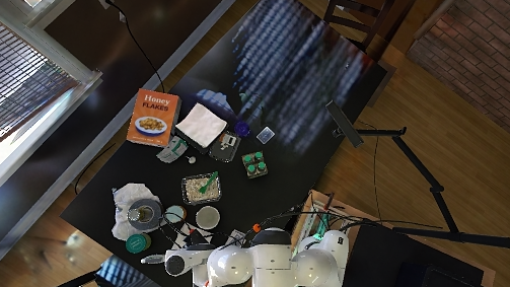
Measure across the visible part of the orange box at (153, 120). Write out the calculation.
Actual span ≈ 29.0 cm
Edge pixels: (148, 144), (160, 92)
Span in the image = √((160 - 148)² + (144 - 92)²) = 53 px
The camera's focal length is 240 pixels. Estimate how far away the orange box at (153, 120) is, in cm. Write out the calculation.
Depth = focal length × actual span / span in the image = 240 × 29.0 / 53 = 131.3 cm
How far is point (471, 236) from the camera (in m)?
0.878
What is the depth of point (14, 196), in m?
1.565
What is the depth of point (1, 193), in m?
1.474
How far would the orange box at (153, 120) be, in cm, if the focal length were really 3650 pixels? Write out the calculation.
Depth = focal length × actual span / span in the image = 3650 × 29.0 / 53 = 1997.2 cm
